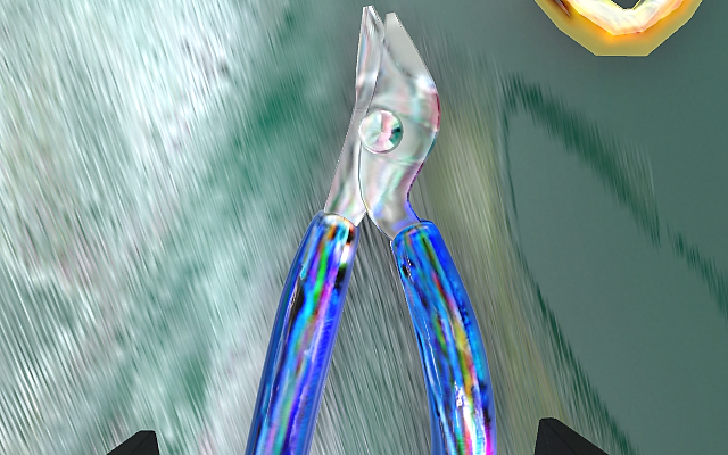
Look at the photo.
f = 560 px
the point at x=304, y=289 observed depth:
117 mm
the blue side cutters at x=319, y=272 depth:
117 mm
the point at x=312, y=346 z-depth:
119 mm
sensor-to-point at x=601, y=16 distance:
101 mm
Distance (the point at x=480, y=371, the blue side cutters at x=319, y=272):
41 mm
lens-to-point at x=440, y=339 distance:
119 mm
